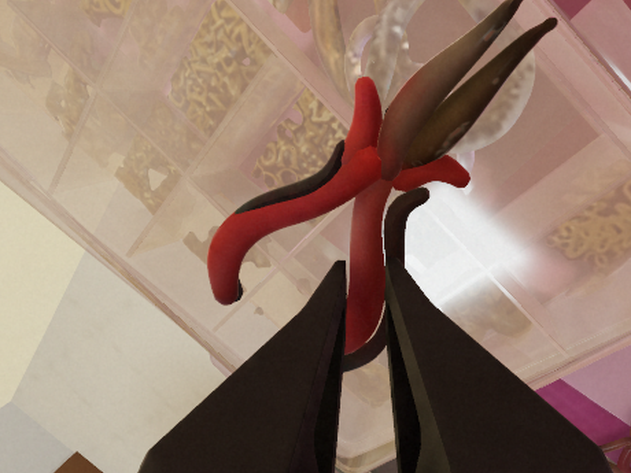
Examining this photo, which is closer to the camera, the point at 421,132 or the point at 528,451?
the point at 528,451

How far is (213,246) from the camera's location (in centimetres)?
12.6

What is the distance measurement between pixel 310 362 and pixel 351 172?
0.05m

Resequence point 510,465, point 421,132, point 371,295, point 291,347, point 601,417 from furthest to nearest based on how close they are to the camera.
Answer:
point 601,417
point 371,295
point 421,132
point 291,347
point 510,465

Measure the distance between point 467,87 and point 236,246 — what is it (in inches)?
3.34

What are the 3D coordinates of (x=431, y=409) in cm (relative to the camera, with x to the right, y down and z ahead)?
(1.6, 2.4, 4.8)

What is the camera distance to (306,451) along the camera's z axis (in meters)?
0.06

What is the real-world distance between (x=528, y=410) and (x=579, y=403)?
155 millimetres

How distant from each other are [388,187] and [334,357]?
51 mm

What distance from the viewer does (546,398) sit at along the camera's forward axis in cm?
15.8

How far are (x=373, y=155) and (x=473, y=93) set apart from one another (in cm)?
2.9

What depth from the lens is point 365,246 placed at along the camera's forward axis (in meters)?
0.10

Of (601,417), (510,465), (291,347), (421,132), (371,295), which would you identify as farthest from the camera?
(601,417)

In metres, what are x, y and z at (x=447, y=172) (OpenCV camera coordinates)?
(0.036, -0.018, 0.092)

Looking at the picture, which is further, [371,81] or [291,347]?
[371,81]

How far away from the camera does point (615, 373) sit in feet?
0.47

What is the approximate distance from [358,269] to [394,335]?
0.02 m

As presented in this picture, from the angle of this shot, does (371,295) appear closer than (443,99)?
No

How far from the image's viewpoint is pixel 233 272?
129 millimetres

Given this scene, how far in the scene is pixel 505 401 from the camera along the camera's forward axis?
0.153ft

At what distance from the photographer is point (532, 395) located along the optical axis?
47 mm

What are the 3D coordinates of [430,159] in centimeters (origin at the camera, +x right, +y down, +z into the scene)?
(3.1, -2.1, 9.1)

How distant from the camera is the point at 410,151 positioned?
91 mm
